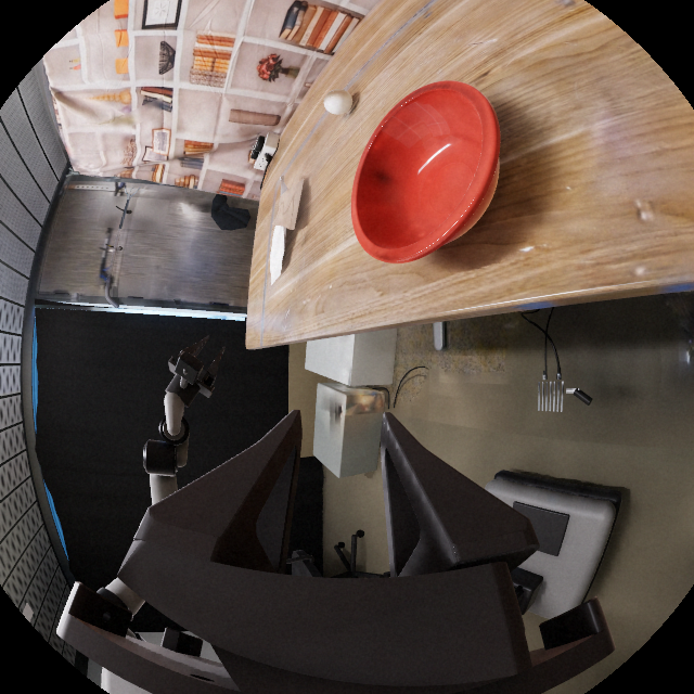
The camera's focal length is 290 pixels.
How far past the fingertips, in the pointing direction, is the red bowl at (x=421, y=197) (inches)? Return JSON. -> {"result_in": 7.4}
How far past the fingertips, in the pointing direction, is point (x=515, y=192) (inches)? Return JSON. -> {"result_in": 4.1}
How far past the fingertips, in the pointing direction, is point (x=338, y=330) (inches)? Return JSON. -> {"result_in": 9.6}
How far past the fingertips, in the pointing direction, is point (x=547, y=257) (inches)? Return JSON. -> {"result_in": 2.6}
How far must the end effector travel sideways and vertically to aim directly at the red bowl (inches)? Return JSON. Positive means right and up. -> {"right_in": 2.7, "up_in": 3.7}
What planar nudge makes the fingers point straight at point (x=515, y=192) (inches)? Return JSON. Use signs: + is right and up. -> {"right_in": 4.7, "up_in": 4.1}
Point (x=547, y=257) is the target. How far do I shift sideways and vertically to align (inches)? Return JSON. Positive means right and up. -> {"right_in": 5.0, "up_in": 2.5}
